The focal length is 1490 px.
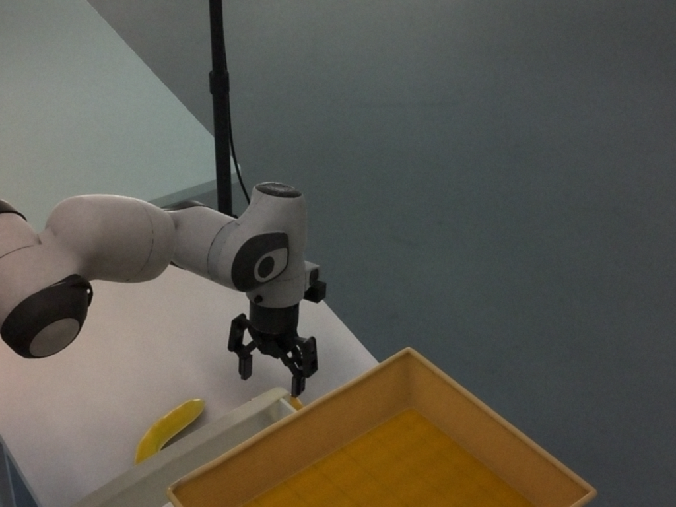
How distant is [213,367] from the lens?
8.128 feet

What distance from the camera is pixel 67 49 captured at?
3255 mm

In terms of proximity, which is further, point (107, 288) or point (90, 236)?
point (107, 288)

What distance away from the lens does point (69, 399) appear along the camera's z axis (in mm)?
2414

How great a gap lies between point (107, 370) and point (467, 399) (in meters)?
0.818

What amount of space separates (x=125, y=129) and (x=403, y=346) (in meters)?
0.975

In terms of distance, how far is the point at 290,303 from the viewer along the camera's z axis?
220.1 centimetres

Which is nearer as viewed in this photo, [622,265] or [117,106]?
[117,106]

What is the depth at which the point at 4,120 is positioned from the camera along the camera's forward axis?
3.038m

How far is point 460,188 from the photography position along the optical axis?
13.578 feet

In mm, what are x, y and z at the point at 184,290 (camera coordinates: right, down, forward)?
(-271, 65, 2631)

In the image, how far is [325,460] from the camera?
1.847 m

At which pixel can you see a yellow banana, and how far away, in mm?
(158, 433), 2302 mm

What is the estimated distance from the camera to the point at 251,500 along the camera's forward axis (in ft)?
5.888

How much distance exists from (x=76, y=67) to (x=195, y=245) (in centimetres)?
121.3

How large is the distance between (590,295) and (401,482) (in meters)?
2.054

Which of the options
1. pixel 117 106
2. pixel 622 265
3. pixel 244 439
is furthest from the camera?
pixel 622 265

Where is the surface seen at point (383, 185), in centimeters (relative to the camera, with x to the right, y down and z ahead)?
(12.6, -18.8, 414.5)
